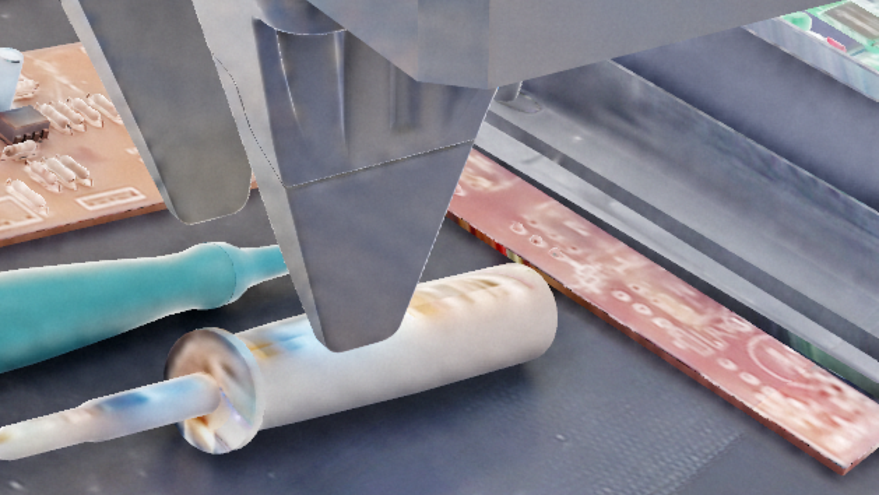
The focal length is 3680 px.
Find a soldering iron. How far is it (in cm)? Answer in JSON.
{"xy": [210, 385], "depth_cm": 57.2}
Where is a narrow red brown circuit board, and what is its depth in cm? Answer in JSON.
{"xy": [568, 239], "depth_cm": 67.9}
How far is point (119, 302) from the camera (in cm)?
59.4
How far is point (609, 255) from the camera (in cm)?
67.8
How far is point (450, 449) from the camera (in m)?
0.602
